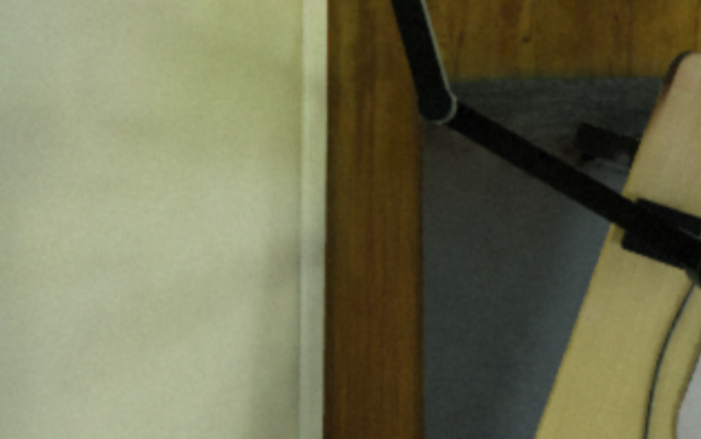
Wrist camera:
* **farther from viewpoint pixel (312,431) vs pixel (435,105):** pixel (312,431)
* **camera range to pixel (693,275):** 0.34 meters
* **measured distance pixel (693,275) to pixel (312,431):** 1.41 meters
* **real distance pixel (435,105) to pixel (659,246):** 0.20 meters
* **pixel (635,252) depth value:** 0.51 meters
* **pixel (659,246) observed depth:** 0.34 meters
* **measured depth of pixel (419,12):** 0.36 meters
